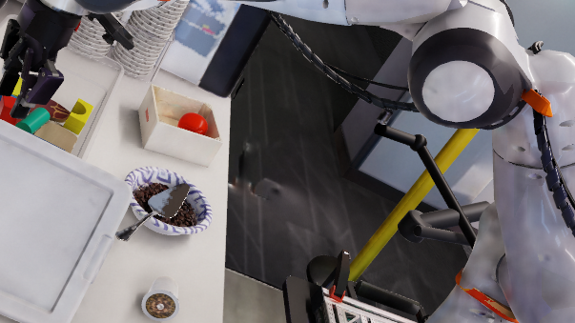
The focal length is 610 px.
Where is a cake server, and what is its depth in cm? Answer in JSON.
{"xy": [166, 199], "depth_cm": 96.8}
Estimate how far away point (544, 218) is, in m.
0.703
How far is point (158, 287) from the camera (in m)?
0.802
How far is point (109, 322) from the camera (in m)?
0.769
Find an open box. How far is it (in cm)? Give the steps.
Location: (164, 132)
Endpoints: (139, 113), (223, 141)
Apparent size = √((223 - 139)² + (141 - 113)²) = 89 px
Actual size ≈ 17.5 cm
Depth = focal length · actual size / apparent size = 610 · 17.5 / 89 = 119.9 cm
